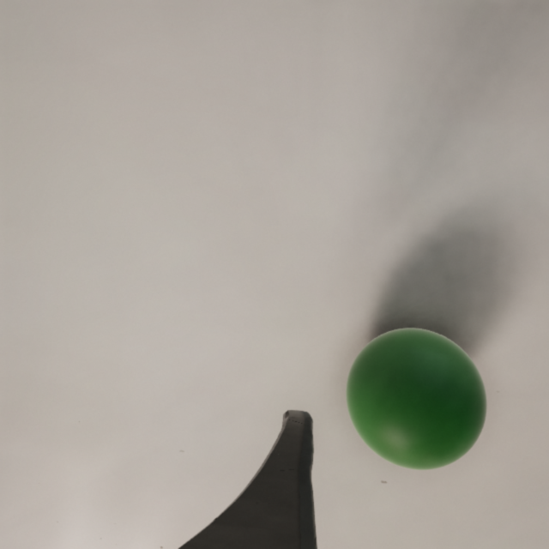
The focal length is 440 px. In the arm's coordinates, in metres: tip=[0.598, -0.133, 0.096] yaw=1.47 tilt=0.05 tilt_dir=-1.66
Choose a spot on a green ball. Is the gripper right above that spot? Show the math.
Green ball: at (390, 400)
Going straight down, the gripper lands at: (436, 432)
Error right in the picture ≈ -0.013 m
Error up in the picture ≈ 0.006 m
Picture right, in the arm's axes = (cos(yaw), sin(yaw)) = (cos(1.47), sin(1.47)) = (0.101, 0.995)
Picture up, in the arm's axes = (-sin(yaw), cos(yaw)) = (-0.995, 0.101)
Move = error right × picture right + error up × picture up = -0.013 × (0.101, 0.995) + 0.006 × (-0.995, 0.101) = (-0.007, -0.012) m
Target = tip + move = (0.598, -0.133) + (-0.007, -0.012) = (0.591, -0.145) m
Distance to move = √((-0.007)² + (-0.012)²) = 0.014 m
Lined up (within 0.02 m)? 0.014 < 0.02, so yes
